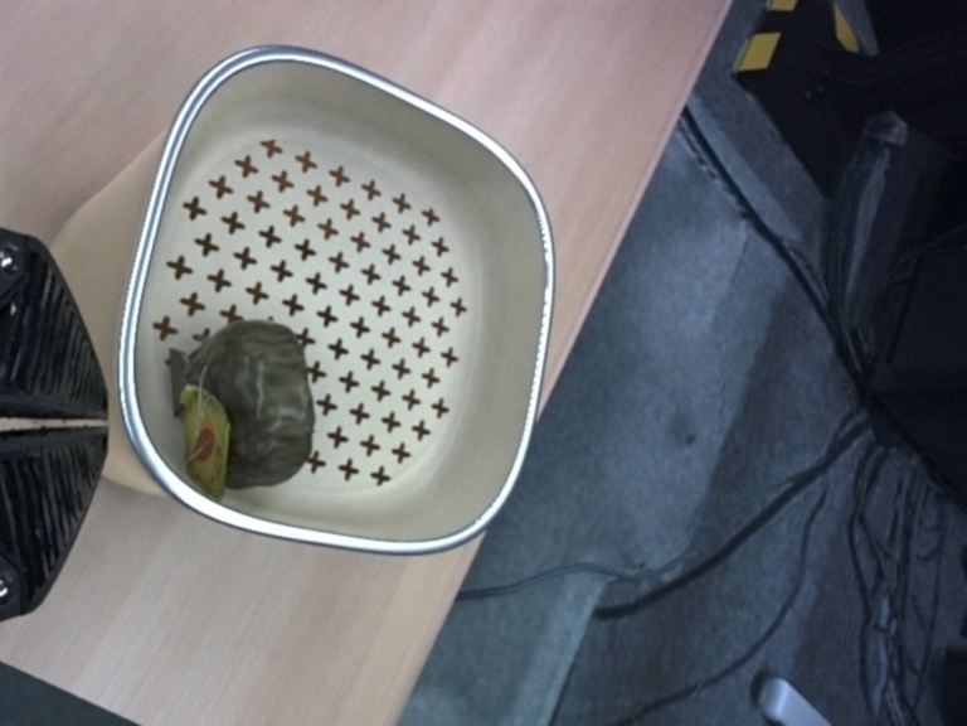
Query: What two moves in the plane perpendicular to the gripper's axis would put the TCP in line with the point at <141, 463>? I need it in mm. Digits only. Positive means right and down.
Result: -10, 10
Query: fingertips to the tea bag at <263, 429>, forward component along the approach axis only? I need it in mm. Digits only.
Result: 57
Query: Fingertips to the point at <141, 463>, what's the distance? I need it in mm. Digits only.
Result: 52
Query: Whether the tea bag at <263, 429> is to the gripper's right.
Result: Yes.
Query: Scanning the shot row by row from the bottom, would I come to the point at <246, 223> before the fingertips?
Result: No.
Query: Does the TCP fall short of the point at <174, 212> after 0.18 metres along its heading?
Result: No.
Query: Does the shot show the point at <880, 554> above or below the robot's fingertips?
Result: Below.
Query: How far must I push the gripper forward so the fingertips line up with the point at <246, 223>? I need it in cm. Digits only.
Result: 9.8
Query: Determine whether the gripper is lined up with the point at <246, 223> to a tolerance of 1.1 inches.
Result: No.
